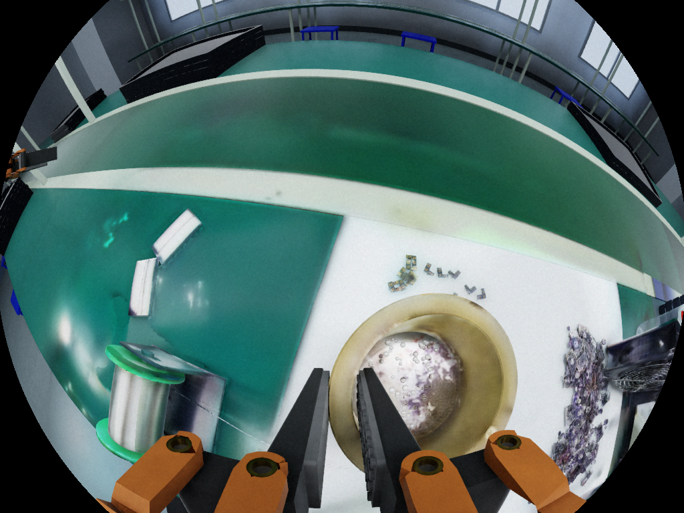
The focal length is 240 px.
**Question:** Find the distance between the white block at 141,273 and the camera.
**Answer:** about 0.203 metres

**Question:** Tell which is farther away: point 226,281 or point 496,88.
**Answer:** point 496,88

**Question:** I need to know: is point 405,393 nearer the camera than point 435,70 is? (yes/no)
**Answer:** yes

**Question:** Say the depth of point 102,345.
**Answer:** about 0.169 metres

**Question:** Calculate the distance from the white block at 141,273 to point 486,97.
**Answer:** about 0.702 metres

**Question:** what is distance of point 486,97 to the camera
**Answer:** about 0.391 metres

